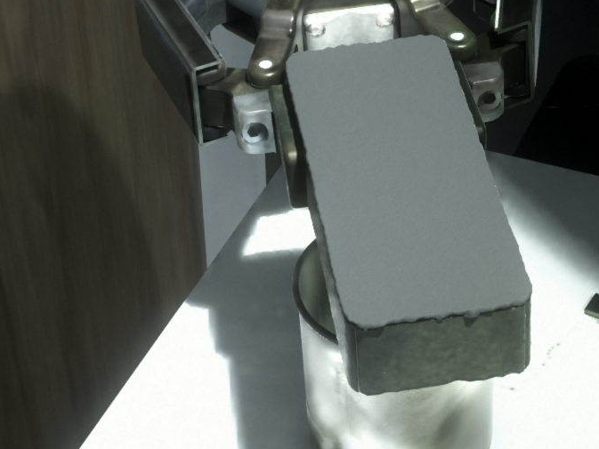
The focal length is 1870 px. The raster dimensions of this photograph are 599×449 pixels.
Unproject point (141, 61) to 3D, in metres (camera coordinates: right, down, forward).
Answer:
(-0.128, -0.132, 1.506)

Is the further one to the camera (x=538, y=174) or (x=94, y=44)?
(x=94, y=44)

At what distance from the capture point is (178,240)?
168.0 cm

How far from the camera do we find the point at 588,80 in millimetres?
837

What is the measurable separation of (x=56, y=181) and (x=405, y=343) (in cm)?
96.2

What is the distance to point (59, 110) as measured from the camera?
1400mm

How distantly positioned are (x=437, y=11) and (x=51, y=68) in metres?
0.80

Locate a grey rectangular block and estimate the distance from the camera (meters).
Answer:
(398, 193), 0.526 meters

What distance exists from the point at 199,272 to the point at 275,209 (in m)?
1.05

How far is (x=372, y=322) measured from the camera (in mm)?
487

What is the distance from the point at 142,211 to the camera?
5.221 feet

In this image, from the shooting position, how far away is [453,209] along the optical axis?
0.52 m

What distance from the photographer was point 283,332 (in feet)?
2.14

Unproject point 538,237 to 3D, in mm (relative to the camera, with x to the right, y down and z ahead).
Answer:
(87, 5, 681)

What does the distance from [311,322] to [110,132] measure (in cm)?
95.6

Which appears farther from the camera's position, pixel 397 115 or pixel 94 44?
pixel 94 44

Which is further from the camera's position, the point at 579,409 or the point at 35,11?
the point at 35,11

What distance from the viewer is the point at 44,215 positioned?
1.43 metres
